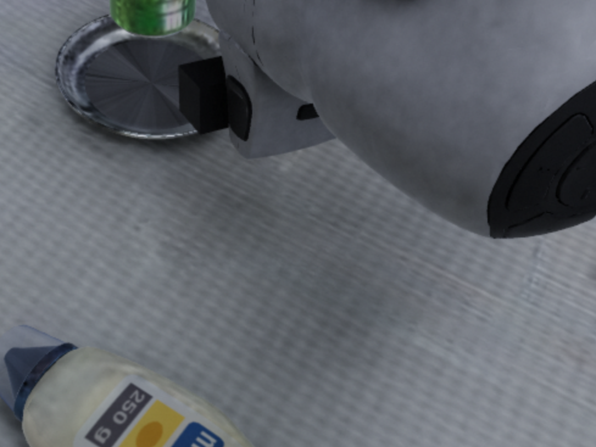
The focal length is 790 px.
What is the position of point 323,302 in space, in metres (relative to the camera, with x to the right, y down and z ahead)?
(0.014, 0.047, 0.473)

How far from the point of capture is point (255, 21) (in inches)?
11.73

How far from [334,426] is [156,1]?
0.900 ft

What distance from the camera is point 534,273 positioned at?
51.7 cm

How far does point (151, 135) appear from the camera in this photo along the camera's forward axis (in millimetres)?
512

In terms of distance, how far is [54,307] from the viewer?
1.433 ft

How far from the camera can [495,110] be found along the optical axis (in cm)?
21.4

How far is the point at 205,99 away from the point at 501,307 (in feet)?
0.768

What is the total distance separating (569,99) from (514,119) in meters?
0.014

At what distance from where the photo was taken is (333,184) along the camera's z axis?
0.534m

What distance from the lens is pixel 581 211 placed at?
24.7cm

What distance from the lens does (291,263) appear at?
1.597 feet

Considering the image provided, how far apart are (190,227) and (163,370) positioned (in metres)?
0.102

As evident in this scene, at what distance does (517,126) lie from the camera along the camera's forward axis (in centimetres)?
21.1

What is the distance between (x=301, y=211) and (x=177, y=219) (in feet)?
0.265

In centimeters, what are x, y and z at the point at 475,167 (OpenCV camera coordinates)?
(4.7, -1.5, 22.2)

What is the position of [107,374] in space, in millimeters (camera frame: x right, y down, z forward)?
(-91, 73, 371)
